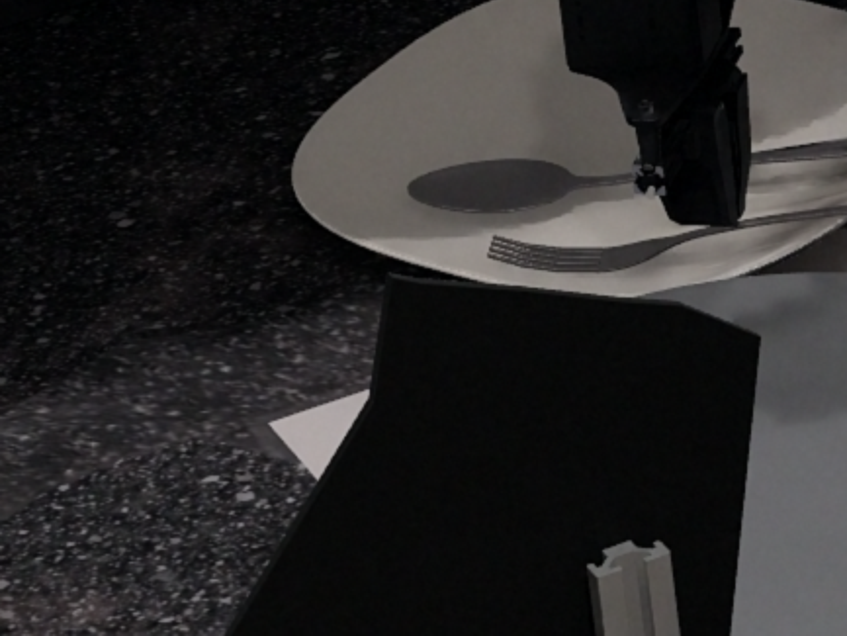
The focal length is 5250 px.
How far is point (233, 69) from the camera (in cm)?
194.6
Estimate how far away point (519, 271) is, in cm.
177.0
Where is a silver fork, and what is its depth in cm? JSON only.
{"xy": [609, 263], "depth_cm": 177.6}
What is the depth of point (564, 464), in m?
1.273
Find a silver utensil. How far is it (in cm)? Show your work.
Location: (505, 190)
Opposite edges: (406, 185), (596, 185)
Size in the image = 596 - 406 = 190 px
Actual size ≈ 6.7 cm
Depth = focal length * actual size / size in the image = 5250 * 6.7 / 190 = 185.1 cm
